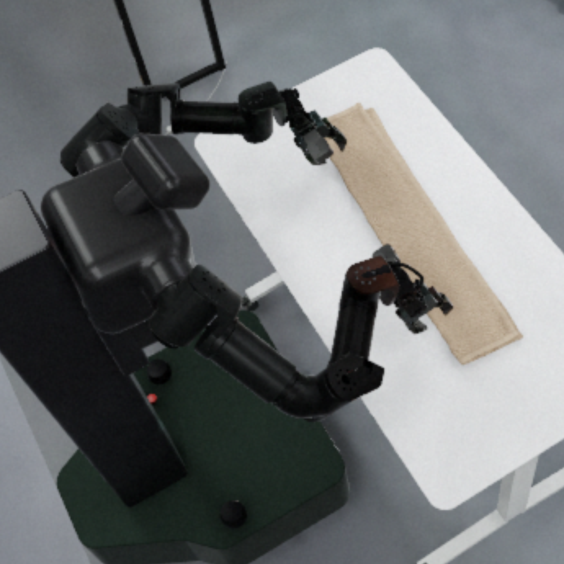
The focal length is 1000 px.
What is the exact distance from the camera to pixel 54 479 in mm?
3076

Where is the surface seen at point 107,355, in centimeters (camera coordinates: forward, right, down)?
(206.4, -35.3, 14.8)

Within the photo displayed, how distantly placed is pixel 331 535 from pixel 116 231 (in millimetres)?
1407

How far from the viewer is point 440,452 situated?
2.143 m

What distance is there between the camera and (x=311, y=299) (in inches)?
93.39

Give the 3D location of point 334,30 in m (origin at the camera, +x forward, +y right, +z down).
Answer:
(3.910, 0.207, -0.999)

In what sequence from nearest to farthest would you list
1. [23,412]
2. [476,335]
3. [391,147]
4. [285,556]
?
1. [476,335]
2. [391,147]
3. [285,556]
4. [23,412]

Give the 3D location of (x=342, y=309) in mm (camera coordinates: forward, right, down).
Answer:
(1988, 121, 55)

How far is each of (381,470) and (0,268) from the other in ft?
5.150

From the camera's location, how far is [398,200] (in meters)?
2.473

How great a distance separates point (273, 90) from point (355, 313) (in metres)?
0.610

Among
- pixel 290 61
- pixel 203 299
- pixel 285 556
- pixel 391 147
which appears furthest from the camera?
pixel 290 61

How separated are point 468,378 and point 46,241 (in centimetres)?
99.3

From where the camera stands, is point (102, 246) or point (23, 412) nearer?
point (102, 246)

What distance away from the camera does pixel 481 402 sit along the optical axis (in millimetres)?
2186

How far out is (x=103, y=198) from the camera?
6.104 feet

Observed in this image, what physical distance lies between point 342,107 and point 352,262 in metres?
0.491

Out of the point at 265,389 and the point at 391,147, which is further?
the point at 391,147

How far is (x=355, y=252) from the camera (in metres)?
2.423

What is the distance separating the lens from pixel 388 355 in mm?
2273

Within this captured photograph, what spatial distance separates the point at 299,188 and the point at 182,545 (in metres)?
0.970

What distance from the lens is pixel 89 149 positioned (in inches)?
77.16

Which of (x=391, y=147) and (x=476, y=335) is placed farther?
(x=391, y=147)
